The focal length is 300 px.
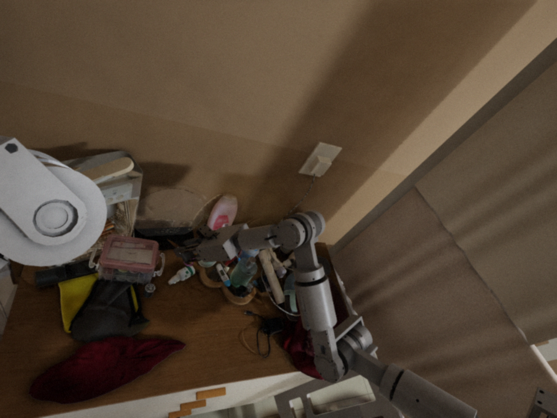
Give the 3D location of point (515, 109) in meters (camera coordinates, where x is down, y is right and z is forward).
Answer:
(-0.216, 0.516, 0.657)

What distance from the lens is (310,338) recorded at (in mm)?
862

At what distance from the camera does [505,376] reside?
681 millimetres

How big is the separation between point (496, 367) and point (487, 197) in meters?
0.392

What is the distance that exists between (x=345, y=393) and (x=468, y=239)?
5.244 feet

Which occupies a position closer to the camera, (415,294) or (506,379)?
(506,379)

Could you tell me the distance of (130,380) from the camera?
0.655 m

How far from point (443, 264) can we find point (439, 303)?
0.105m

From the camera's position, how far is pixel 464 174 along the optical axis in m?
0.747

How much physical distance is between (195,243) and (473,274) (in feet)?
2.288

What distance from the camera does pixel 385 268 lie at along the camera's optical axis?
3.109ft

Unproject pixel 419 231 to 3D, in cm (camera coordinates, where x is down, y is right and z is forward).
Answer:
(6.2, 40.0, 85.6)

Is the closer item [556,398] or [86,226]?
[86,226]

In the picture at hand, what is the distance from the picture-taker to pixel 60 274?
0.714m

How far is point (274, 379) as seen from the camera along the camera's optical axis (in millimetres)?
935

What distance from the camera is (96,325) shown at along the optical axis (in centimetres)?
69.8

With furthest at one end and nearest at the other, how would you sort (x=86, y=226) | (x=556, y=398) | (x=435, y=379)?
(x=435, y=379), (x=556, y=398), (x=86, y=226)
